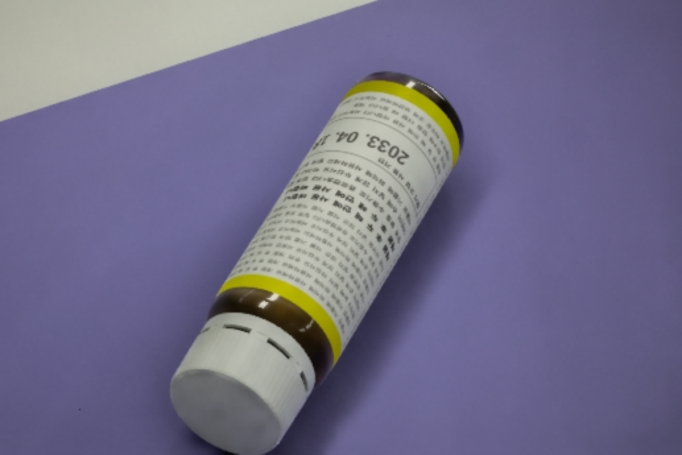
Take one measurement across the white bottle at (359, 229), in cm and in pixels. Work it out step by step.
True size ≈ 2.4 cm
Edge pixels: (287, 184), (400, 255)
Size in the image = sqrt((400 - 287)^2 + (255 - 184)^2) = 133 px
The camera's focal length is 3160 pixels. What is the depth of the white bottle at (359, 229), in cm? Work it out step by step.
Depth = focal length * true size / size in the image = 3160 * 2.4 / 133 = 57.0 cm
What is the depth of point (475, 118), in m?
0.602
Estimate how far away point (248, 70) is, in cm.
60.9
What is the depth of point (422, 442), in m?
0.549
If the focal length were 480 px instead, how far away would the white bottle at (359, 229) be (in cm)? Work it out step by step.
Depth = focal length * true size / size in the image = 480 * 2.4 / 133 = 8.7 cm
